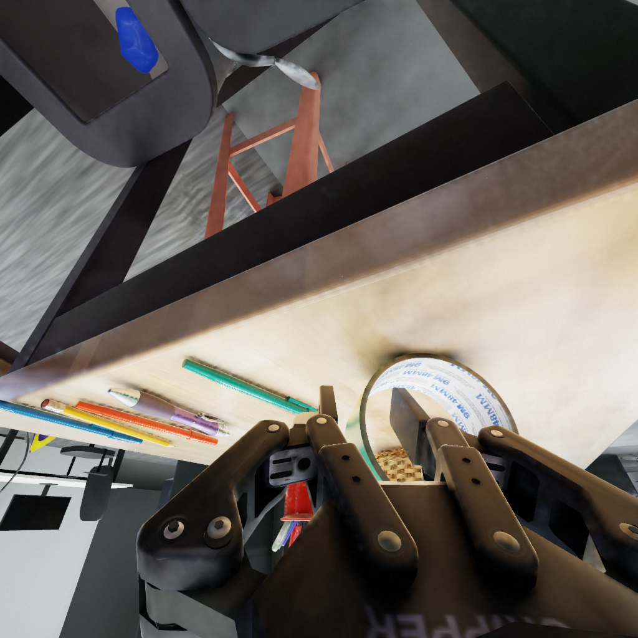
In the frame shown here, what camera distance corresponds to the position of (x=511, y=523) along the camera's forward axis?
2.72 inches

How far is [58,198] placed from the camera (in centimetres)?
123.3

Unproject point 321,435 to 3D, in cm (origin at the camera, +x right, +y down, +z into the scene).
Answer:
(0.1, 4.2, 10.8)

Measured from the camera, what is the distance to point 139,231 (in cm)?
49.0

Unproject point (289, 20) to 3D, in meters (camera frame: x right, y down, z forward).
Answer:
(-0.038, -0.382, 0.388)

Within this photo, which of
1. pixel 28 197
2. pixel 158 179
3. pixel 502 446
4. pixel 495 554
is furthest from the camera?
pixel 28 197

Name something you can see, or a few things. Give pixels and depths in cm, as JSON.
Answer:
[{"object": "purple pen", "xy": [195, 420], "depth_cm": 27.2}, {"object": "green writing utensil", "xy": [266, 395], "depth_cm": 22.3}, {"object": "stool", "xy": [302, 138], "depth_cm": 72.6}, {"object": "blue writing utensil", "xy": [40, 415], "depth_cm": 27.3}]

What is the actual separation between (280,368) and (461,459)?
0.126m

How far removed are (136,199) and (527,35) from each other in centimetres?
53.6

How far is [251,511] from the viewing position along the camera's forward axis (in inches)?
3.74

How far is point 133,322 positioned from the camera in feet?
0.702

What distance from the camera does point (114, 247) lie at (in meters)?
0.445

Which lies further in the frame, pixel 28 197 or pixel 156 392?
pixel 28 197

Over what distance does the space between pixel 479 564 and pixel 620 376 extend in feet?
0.707

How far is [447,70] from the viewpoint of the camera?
2.870ft

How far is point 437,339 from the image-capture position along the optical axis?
0.164 metres

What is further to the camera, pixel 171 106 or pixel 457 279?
pixel 171 106

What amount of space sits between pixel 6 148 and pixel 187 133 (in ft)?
3.605
